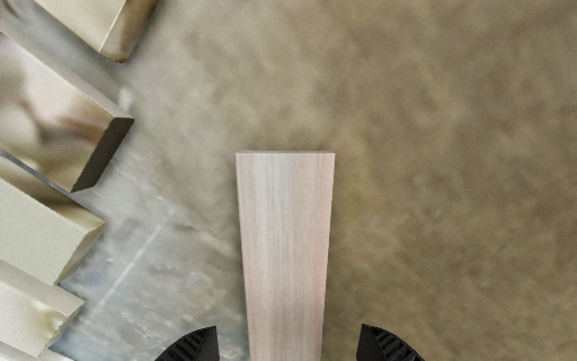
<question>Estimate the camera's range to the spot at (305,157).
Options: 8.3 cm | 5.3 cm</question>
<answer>8.3 cm</answer>
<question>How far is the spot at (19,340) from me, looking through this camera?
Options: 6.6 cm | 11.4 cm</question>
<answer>11.4 cm</answer>
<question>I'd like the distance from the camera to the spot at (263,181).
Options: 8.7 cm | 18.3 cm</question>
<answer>8.7 cm</answer>
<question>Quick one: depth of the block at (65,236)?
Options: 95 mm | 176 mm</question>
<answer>95 mm</answer>
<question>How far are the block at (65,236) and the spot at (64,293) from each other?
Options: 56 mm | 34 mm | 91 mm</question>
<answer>56 mm</answer>
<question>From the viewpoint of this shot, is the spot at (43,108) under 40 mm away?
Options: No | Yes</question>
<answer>No</answer>
